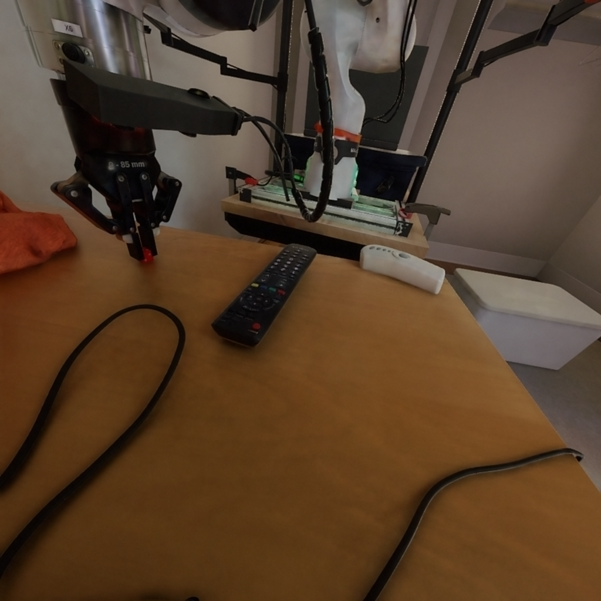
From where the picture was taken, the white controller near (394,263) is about thirty-eight centimetres away.
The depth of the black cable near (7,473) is thirteen centimetres.
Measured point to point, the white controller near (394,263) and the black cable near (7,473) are forty-two centimetres apart.
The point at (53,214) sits thirty-nine centimetres from the camera.
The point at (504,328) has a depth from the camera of one hundred twenty-eight centimetres.
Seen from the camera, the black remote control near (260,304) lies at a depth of twenty-five centimetres.
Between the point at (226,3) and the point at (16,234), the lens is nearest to the point at (226,3).
